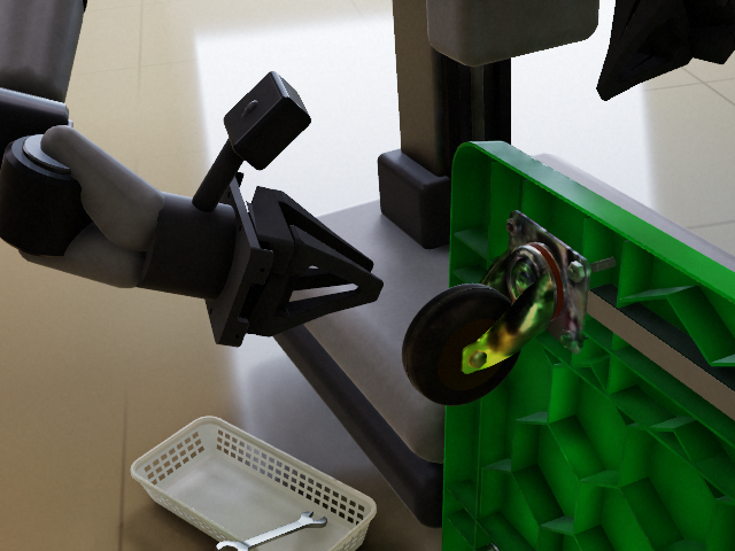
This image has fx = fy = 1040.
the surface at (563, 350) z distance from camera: 78cm
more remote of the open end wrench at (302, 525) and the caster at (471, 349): The open end wrench
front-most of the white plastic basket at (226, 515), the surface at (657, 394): The surface at (657, 394)
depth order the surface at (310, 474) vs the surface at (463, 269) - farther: The surface at (310, 474)
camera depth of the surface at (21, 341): 152cm
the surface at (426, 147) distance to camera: 124cm
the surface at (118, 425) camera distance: 133cm
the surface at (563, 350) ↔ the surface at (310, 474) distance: 46cm
